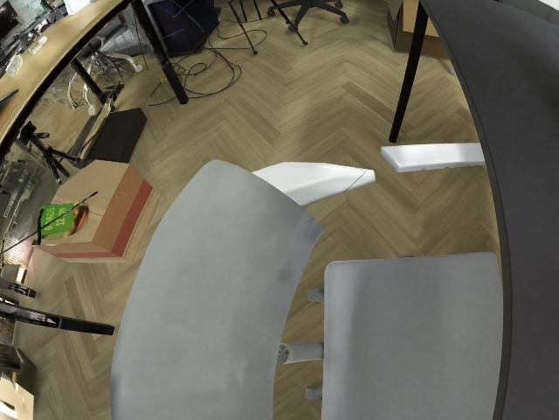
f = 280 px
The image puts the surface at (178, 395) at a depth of 0.23 m.
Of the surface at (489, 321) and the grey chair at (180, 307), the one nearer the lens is the grey chair at (180, 307).
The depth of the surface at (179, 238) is 0.26 m.
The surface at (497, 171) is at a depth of 0.29 m.
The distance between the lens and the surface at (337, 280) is 0.56 m.
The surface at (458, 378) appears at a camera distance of 0.42 m.
